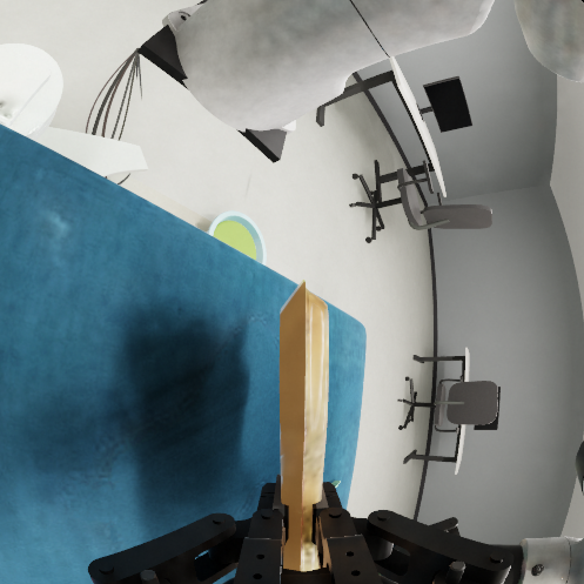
1. How much distance separates the camera from the surface at 228,76? I need it in mm. Tell me briefly.
The camera depth at the surface at 228,76 is 172 millimetres.
2. Ranking the surface at 401,18 and the surface at 209,543 by distance from the camera, which comes out farther? Answer in a sentence.
Comparing the surface at 209,543 and the surface at 401,18, the more distant object is the surface at 401,18.
3. Which is further off, the surface at 208,362 or the surface at 292,300? Answer in a sentence.
Comparing the surface at 208,362 with the surface at 292,300, the object at greater depth is the surface at 208,362.
4. depth from camera for the surface at 307,551
I need it in mm. Answer in a sentence.
In camera coordinates, the surface at 307,551 has a depth of 87 millimetres.
5. Estimate depth: the surface at 254,499. I need it in mm. Answer in a sentence.
The camera is separated from the surface at 254,499 by 196 millimetres.
6. Could you work out the distance between the surface at 208,362 and the surface at 401,18? I need it in mm. Answer in a sentence.
The distance from the surface at 208,362 to the surface at 401,18 is 267 millimetres.
